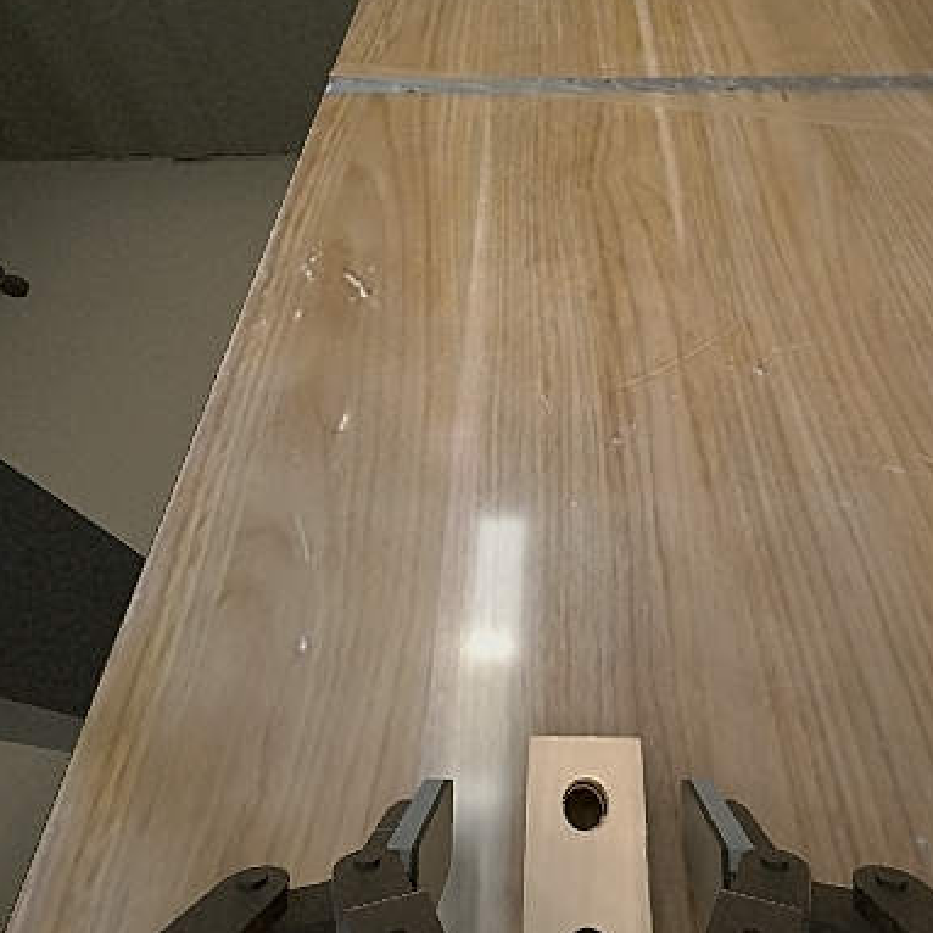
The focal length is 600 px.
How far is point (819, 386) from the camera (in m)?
0.260
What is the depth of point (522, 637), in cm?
20.3
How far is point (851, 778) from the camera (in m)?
0.180
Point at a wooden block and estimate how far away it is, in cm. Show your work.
Position in the image: (588, 892)
Edges: (526, 856), (647, 856)
Size in the image = 647 - 526 = 121 px
Actual size ≈ 2.9 cm
Distance = focal length × actual size / size in the image = 600 × 2.9 / 121 = 14.4 cm
